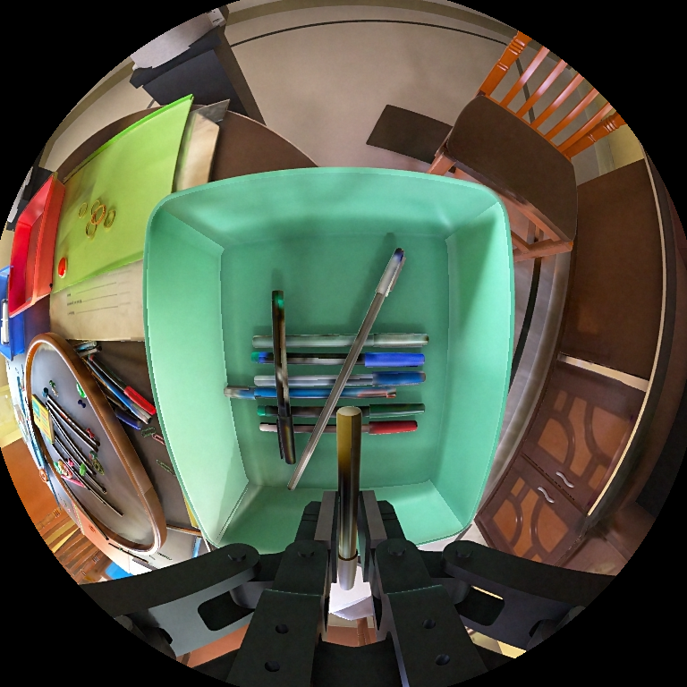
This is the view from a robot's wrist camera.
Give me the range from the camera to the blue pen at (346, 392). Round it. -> Approx. 8 inches.
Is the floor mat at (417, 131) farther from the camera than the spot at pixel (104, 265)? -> Yes.
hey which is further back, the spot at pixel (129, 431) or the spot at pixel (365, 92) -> The spot at pixel (365, 92).
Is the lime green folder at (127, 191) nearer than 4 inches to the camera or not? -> No.
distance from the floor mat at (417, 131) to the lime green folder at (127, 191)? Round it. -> Approx. 45 inches.
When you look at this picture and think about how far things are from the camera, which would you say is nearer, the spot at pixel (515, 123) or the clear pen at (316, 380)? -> The clear pen at (316, 380).
